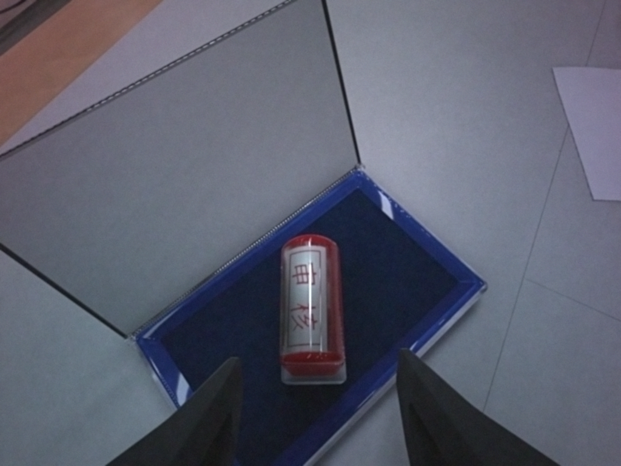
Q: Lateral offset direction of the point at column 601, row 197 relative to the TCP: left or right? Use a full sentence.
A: The point at column 601, row 197 lies to the gripper's right.
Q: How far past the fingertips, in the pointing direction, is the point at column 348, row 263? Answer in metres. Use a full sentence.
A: Only counting the approach direction, the point at column 348, row 263 is forward of the fingertip plane by 0.062m.
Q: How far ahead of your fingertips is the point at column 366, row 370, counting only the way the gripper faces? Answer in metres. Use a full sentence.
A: To be level with the point at column 366, row 370, the gripper must still advance 0.027m.
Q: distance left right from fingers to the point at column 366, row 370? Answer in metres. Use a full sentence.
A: The sideways correction needed to align the end effector with the point at column 366, row 370 is 0.020m to the right.
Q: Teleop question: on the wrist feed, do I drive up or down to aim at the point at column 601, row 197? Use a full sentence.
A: The gripper, to aim squarely at the point at column 601, row 197, must move in the image up.
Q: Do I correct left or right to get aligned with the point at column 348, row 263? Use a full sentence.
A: To bring the tool in line with the point at column 348, row 263, nudge it right.
